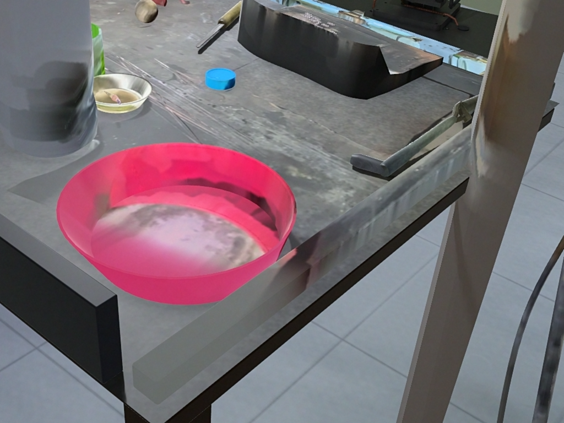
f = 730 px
camera to the surface at (77, 110) distance pls
No need to be exact.
The camera is 0.60 meters from the surface at (77, 110).
What is the distance between the camera and the surface at (47, 137)? No need to be exact.
0.60 meters, roughly.
How far is the large black block at pixel (369, 68) from me, looking through this camera? No need to be exact.
Depth: 0.74 meters.
i need the depth for the blue plastic cap at pixel (217, 76)
No need to be exact.
It's 0.75 meters away.
